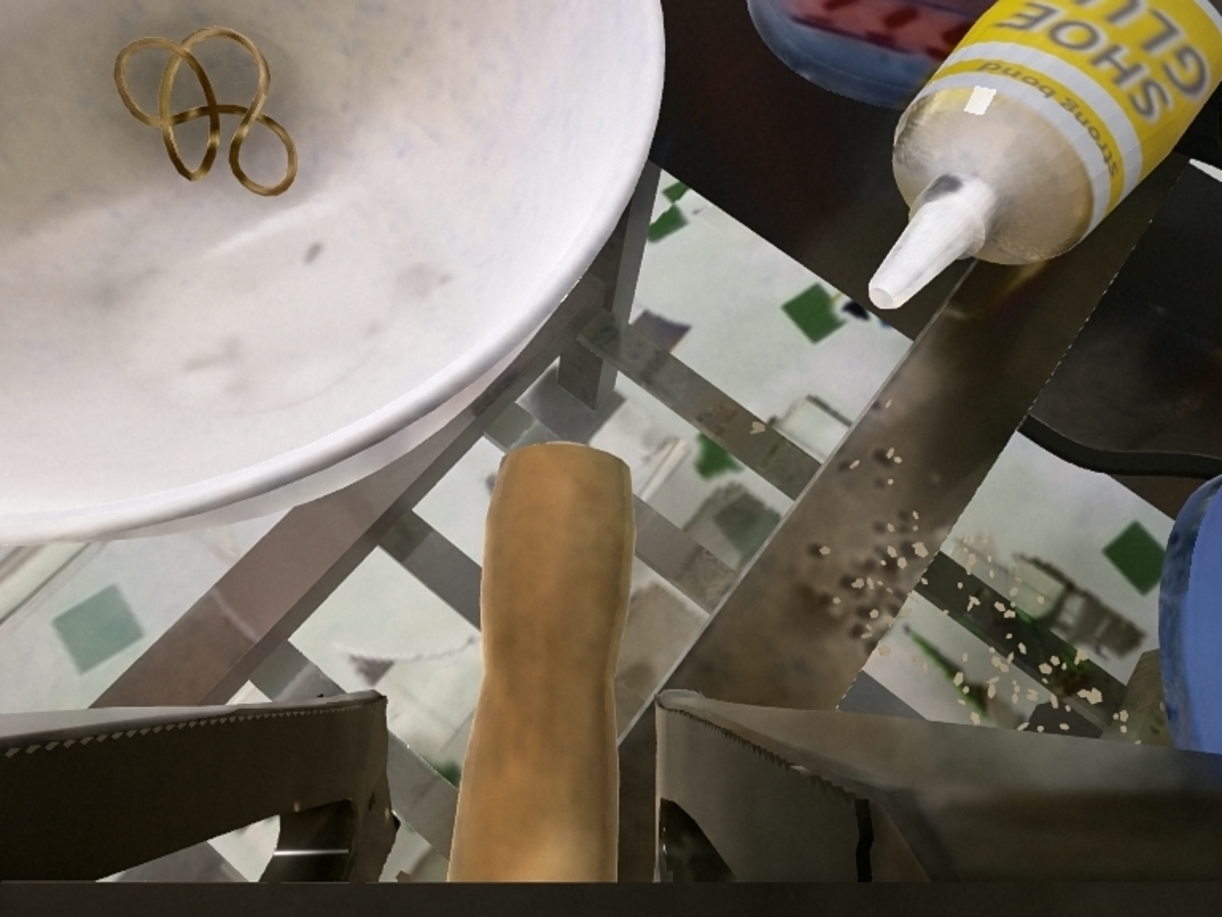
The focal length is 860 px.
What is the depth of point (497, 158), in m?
0.133
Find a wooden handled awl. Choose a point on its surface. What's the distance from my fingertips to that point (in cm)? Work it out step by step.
Where the fingertips would meet: at (522, 752), depth ≈ 9.4 cm
Wooden handled awl: at (537, 799), depth ≈ 10.3 cm
Ahead = object depth − fingertip depth = 10.3 − 9.4 = 0.9 cm
Right of the fingertips ≈ 0.1 cm
Down from the fingertips ≈ 0.9 cm
Straight-line distance = √(ahead² + right² + down²) = √(0.9² + 0.1² + 0.9²) = 1.3 cm
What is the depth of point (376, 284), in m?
0.141
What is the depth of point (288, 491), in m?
0.076
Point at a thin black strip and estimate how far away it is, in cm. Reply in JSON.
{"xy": [1197, 465], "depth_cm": 14.9}
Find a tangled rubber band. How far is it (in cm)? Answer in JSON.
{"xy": [126, 53], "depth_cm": 13.5}
